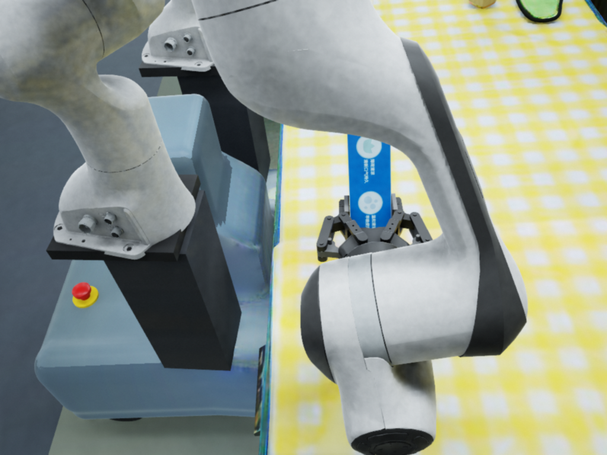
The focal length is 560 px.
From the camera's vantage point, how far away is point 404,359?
44.3cm

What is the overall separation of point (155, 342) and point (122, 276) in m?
0.210

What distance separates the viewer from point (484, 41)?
1177 millimetres

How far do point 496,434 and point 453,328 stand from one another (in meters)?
0.288

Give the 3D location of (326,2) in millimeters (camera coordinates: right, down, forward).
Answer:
(13, -131, 324)

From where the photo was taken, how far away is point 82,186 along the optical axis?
809 mm

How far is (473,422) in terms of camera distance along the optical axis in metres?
0.644

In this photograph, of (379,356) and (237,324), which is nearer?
(379,356)

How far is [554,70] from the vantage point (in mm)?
1086

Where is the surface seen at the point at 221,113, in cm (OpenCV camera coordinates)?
(-18.8, -26.1, 127.3)

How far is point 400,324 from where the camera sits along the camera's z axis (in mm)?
423

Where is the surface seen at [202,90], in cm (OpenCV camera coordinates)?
(-22.3, -30.3, 123.0)

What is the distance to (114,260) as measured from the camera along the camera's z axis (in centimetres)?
88.5

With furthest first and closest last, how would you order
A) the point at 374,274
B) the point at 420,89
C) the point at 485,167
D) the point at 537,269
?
1. the point at 485,167
2. the point at 537,269
3. the point at 374,274
4. the point at 420,89

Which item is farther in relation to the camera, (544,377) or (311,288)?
(544,377)

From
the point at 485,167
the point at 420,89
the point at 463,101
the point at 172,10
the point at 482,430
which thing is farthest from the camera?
the point at 172,10

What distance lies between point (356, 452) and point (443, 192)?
375 mm

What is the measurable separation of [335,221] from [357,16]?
0.378 m

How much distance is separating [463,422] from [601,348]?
0.671 ft

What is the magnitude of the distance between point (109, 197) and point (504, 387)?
1.903 ft

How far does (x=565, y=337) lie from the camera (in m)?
0.706

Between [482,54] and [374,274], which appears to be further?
[482,54]

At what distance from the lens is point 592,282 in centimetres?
75.7
